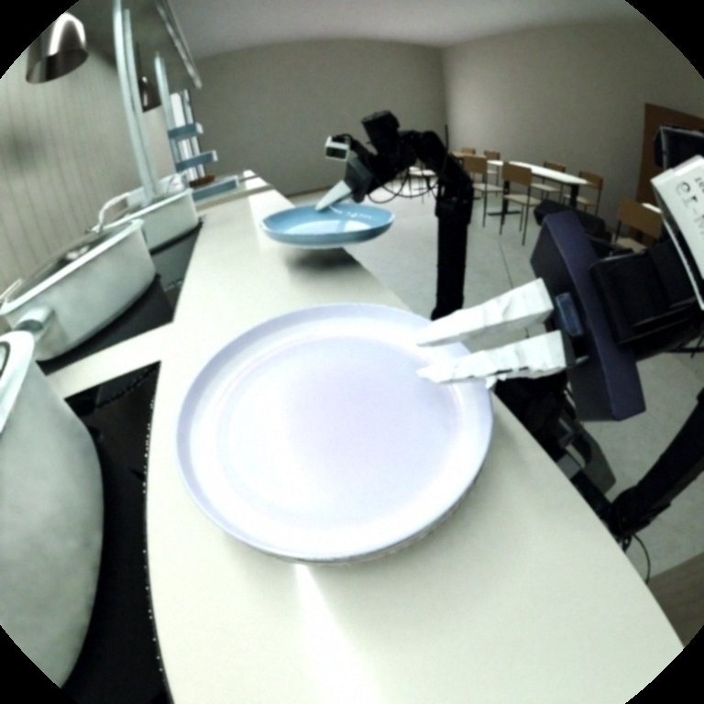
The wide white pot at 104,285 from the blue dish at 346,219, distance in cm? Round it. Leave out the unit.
40

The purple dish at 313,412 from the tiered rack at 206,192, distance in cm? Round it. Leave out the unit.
169

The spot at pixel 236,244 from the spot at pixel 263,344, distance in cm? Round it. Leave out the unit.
43

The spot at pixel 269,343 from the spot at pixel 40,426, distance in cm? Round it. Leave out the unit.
19

